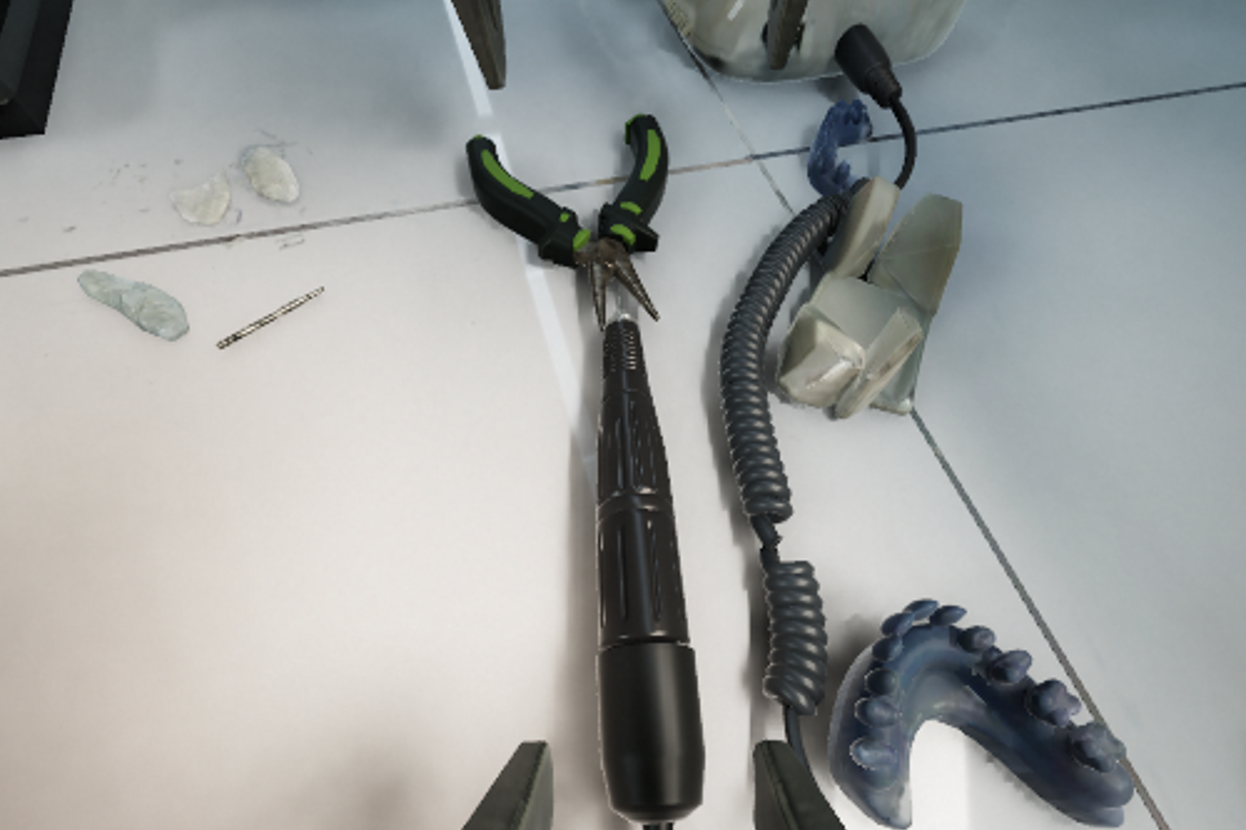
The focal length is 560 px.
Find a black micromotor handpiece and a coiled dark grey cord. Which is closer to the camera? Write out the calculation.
Black micromotor handpiece: pixel (651, 748), depth ≈ 12.1 cm
Coiled dark grey cord: pixel (743, 340), depth ≈ 18.6 cm
Compare the depths: 12.1 < 18.6
Closer to the camera: black micromotor handpiece
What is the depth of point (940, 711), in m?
0.142
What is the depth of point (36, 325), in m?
0.194
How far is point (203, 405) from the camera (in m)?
0.183
